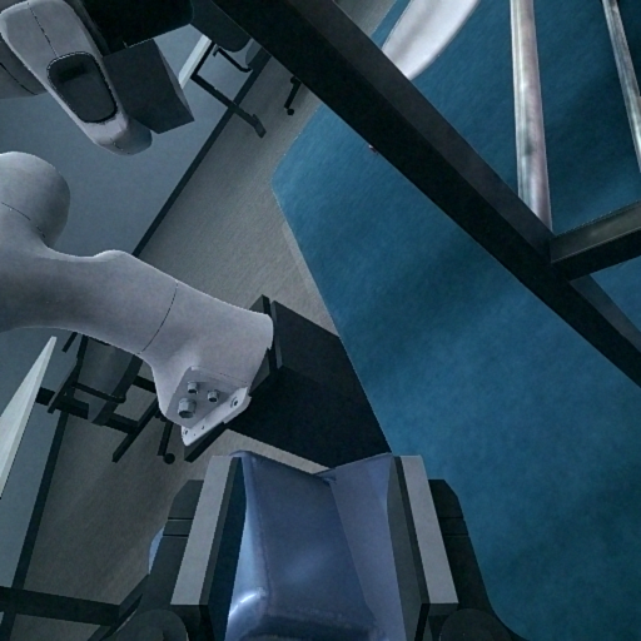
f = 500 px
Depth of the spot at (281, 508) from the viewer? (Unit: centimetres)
54.6 cm
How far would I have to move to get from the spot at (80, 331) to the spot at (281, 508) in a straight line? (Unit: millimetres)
309 mm
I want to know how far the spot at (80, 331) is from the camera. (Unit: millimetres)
586 mm
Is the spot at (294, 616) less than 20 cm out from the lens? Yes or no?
no
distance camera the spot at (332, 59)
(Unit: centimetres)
10.7 cm
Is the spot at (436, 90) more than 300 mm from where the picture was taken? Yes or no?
yes
